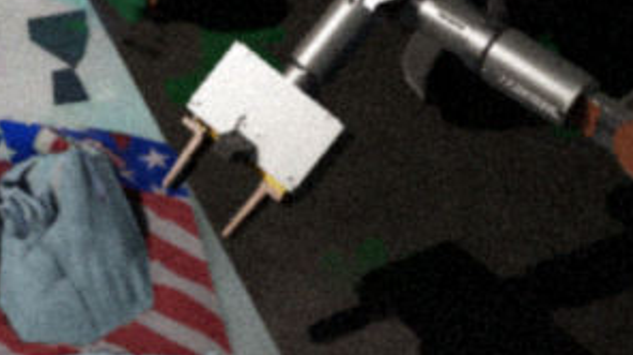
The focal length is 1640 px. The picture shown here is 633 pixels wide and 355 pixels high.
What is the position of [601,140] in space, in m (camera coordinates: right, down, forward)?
(0.269, -0.035, 1.538)

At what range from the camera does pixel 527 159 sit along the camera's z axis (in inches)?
78.45

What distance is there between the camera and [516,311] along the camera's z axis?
1857mm

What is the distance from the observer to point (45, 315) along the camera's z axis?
1.747 m

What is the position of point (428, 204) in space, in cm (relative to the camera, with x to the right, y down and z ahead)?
(13.3, 3.2, 193.1)

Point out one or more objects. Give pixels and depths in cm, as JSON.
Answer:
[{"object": "grey crumpled cloth", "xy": [73, 272], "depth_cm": 176.8}]

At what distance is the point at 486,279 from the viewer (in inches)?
73.92

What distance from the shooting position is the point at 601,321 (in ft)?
6.116

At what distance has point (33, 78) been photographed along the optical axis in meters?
1.965

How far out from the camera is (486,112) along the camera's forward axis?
6.656 feet

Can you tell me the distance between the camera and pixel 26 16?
2.022 meters
